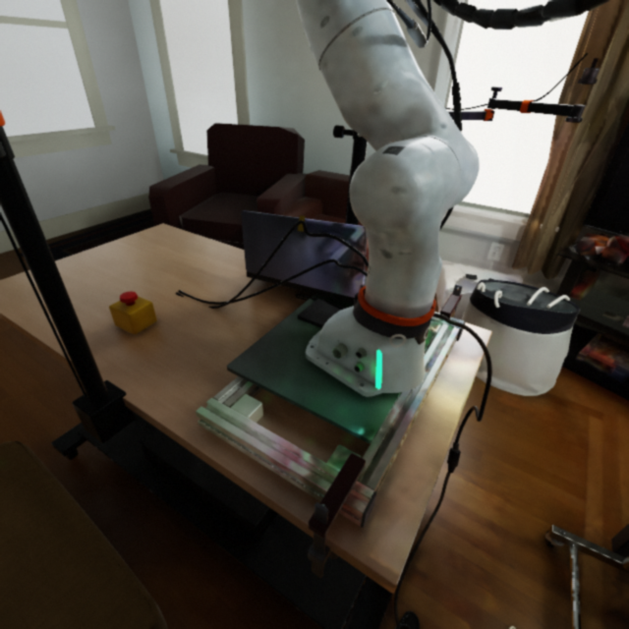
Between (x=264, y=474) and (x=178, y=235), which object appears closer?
(x=264, y=474)

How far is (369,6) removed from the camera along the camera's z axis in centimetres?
43.0

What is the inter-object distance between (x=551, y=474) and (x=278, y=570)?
1063mm

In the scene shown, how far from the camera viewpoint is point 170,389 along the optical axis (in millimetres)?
699

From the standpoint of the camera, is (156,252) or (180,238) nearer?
(156,252)

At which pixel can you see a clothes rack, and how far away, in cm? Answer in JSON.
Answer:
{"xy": [575, 543], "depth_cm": 107.5}

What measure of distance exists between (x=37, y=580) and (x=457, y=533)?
3.674 ft

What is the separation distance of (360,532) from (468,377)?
39.2 centimetres

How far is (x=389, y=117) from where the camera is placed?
1.580 feet

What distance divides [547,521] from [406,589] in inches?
21.72

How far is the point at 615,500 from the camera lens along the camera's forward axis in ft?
4.26

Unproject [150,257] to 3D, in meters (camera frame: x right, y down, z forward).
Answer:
(-0.517, -0.182, 1.165)

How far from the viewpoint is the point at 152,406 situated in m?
0.67

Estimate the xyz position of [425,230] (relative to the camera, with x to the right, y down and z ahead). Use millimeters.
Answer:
(137, -104, 458)

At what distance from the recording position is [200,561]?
3.625 feet

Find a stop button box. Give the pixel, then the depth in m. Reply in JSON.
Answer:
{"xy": [136, 308], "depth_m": 0.822}

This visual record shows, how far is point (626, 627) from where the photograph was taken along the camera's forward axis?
1.00 metres

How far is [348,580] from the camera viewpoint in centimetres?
96.0

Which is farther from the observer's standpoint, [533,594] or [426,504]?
[533,594]
